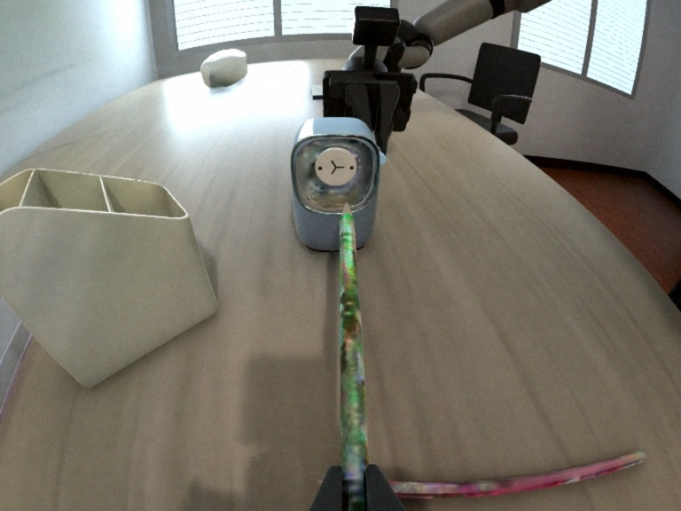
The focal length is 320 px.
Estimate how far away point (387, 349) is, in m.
0.175
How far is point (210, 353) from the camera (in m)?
0.170
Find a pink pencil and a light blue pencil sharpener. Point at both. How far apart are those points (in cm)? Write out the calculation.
Pink pencil: at (473, 487), depth ≈ 10.5 cm
Light blue pencil sharpener: at (324, 175), depth ≈ 19.5 cm
Gap in the image plane ≈ 16.8 cm
Depth gap = 19.5 - 10.5 = 9.0 cm
Total distance = √(gap in the image plane² + depth gap²) = √(16.8² + 9.0²) = 19.1 cm
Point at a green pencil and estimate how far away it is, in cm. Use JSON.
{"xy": [349, 447], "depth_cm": 7.5}
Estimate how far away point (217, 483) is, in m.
0.113
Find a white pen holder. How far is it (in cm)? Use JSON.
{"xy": [134, 243], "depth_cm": 13.0}
